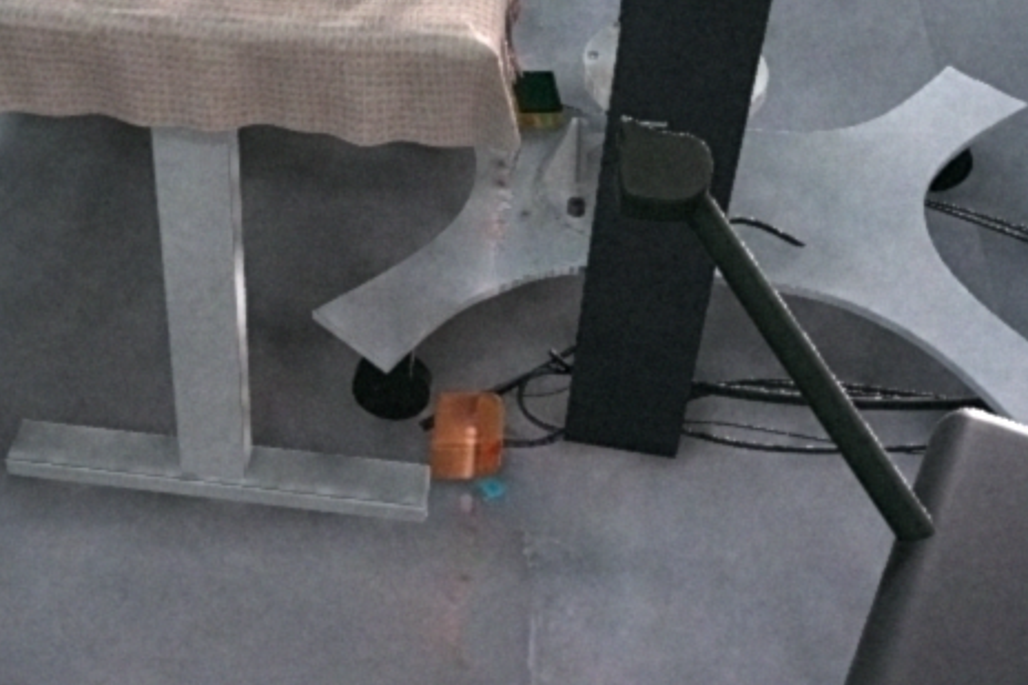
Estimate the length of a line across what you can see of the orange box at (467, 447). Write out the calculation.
Actual size ≈ 10.7 cm
Endpoints: (467, 392), (467, 478)
Size in the image = 478 − 392 = 86 px
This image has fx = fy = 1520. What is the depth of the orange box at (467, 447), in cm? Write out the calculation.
Depth = focal length × actual size / size in the image = 1520 × 10.7 / 86 = 189.1 cm
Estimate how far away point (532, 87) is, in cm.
219.8
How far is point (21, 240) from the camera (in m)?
2.245
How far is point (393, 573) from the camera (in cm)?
176.5
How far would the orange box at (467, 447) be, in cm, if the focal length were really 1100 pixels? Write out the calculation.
Depth = focal length × actual size / size in the image = 1100 × 10.7 / 86 = 136.9 cm
